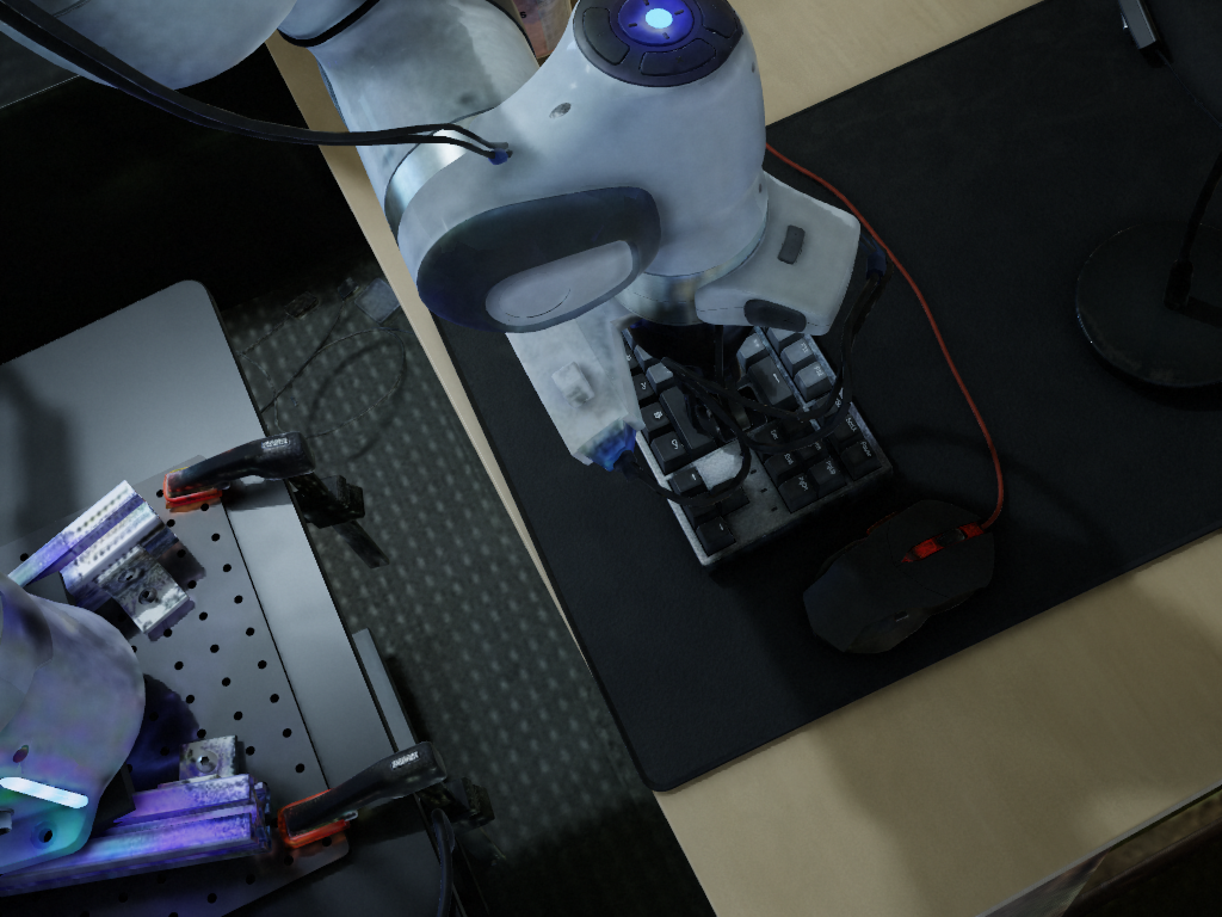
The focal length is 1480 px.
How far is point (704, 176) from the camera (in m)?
0.650
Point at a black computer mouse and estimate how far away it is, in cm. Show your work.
Pixel: (882, 596)
Endpoints: (812, 632), (979, 522)
Apparent size = √((979 - 812)² + (632 - 522)²) = 200 px
Actual size ≈ 12.1 cm
Depth = focal length · actual size / apparent size = 1480 · 12.1 / 200 = 89.5 cm
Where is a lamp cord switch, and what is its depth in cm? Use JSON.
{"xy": [1131, 16], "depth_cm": 103.2}
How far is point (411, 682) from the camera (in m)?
1.748
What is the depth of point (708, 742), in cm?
87.6
